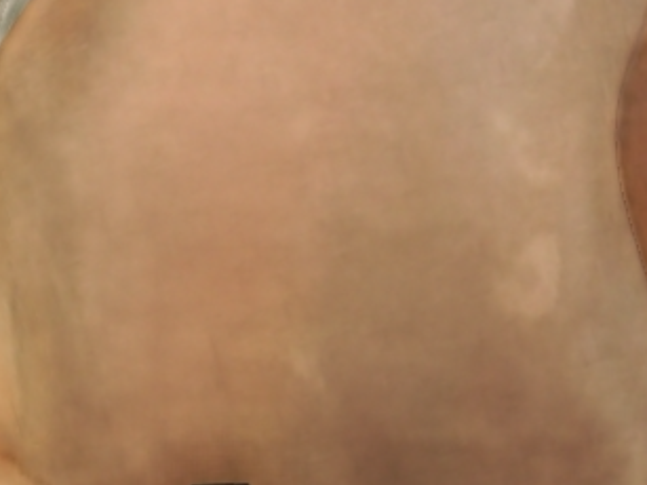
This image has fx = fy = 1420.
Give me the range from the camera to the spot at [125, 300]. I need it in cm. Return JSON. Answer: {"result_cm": 16.9}
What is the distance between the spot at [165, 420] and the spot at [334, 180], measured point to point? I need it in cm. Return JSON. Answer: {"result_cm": 3.6}
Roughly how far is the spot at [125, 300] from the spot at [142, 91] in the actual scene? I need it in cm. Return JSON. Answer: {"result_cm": 2.5}
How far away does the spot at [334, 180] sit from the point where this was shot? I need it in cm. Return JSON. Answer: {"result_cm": 16.8}
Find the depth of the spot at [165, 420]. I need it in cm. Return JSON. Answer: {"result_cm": 17.3}
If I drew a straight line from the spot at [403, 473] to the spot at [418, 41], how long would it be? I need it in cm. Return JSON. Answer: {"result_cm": 5.3}
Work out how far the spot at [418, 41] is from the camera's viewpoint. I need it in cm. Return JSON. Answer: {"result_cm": 16.6}
